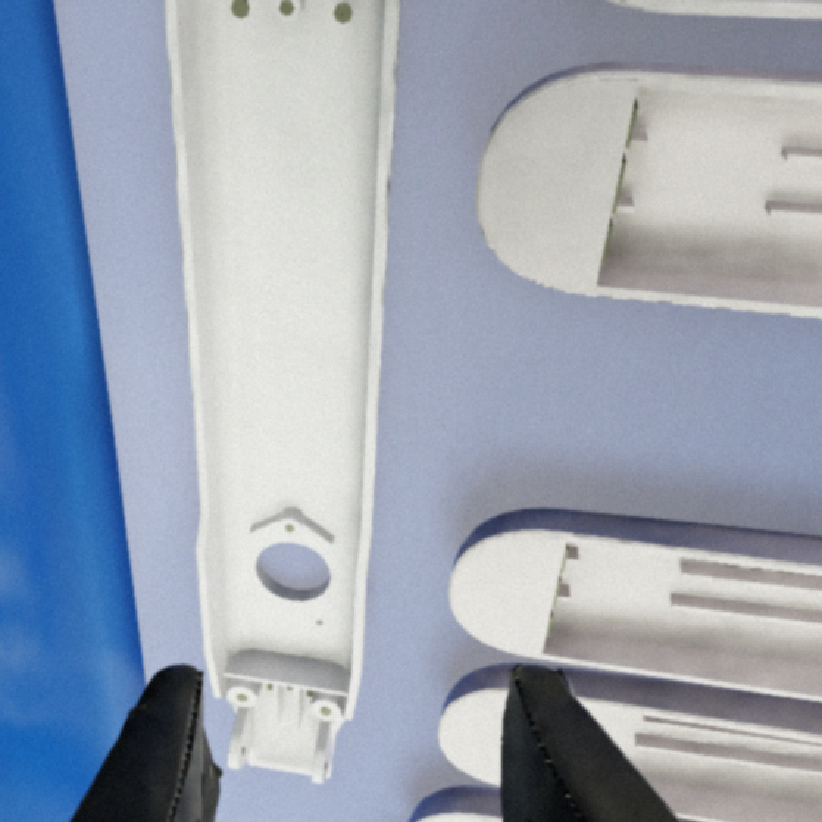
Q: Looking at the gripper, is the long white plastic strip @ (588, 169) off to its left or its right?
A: right
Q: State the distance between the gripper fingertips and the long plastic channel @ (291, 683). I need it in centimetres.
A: 8.3 cm
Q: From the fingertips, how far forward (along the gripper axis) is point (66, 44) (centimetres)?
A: 7.0 cm
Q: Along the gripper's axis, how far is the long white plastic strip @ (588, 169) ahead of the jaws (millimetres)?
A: 46 mm
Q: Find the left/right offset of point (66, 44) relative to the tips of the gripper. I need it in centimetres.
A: left: 3.6 cm
